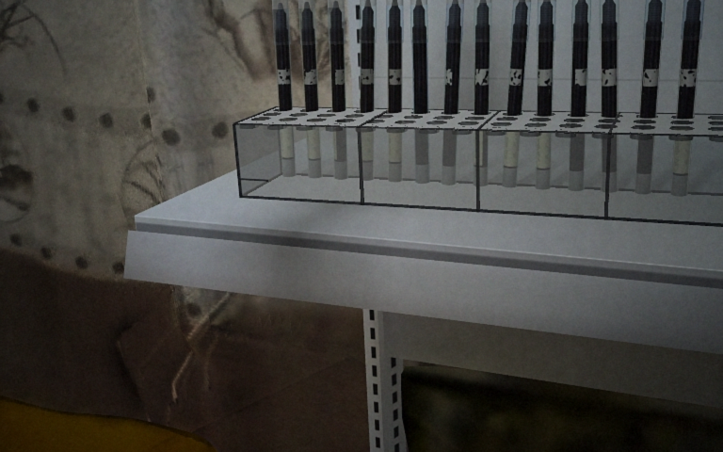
1. Please tell me the depth of the point at (418, 225) as seen from the camera.
A. 45.2 cm B. 24.2 cm
A
2. Please tell me the depth of the clear display holder located at (631, 165) as seen from the camera.
A. 43.1 cm B. 63.4 cm
A
3. Please tell me the depth of the pen located at (697, 22) as seen from the camera.
A. 13.3 cm B. 24.2 cm C. 44.0 cm D. 80.2 cm
C
